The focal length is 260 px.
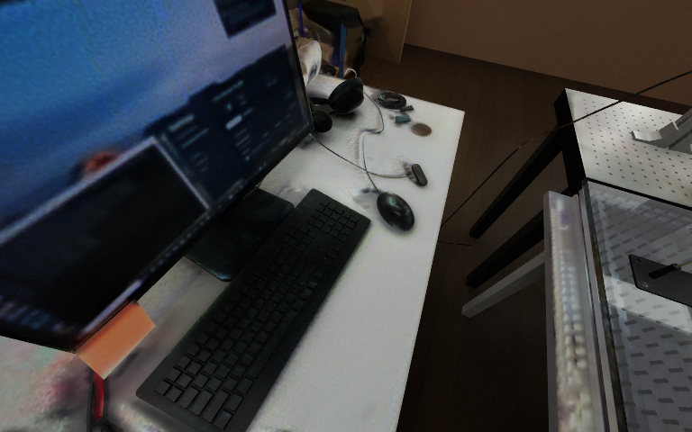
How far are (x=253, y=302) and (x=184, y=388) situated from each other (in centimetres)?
14.2

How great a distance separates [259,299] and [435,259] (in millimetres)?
1052

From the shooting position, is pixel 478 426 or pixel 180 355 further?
pixel 478 426

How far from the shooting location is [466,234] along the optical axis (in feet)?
4.58

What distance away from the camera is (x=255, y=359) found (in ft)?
1.30

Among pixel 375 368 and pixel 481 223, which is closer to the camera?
pixel 375 368

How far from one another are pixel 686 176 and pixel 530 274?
0.40 metres

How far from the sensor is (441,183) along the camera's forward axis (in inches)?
25.24

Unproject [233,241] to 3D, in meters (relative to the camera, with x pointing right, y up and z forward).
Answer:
(-0.221, -0.050, 0.509)

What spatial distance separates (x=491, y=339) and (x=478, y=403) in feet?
0.83

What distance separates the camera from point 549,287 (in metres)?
0.50

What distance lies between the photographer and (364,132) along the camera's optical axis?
2.423 ft

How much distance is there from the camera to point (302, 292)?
45.8 cm

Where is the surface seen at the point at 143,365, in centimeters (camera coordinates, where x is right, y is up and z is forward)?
(-31.0, -23.0, 39.7)

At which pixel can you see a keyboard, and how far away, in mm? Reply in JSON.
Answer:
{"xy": [230, 364], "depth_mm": 388}

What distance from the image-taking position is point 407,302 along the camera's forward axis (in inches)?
18.49

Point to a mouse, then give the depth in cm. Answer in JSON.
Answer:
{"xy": [397, 214], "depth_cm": 53.5}

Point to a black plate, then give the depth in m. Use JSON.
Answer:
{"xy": [646, 276], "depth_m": 0.451}

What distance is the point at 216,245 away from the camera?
503 mm
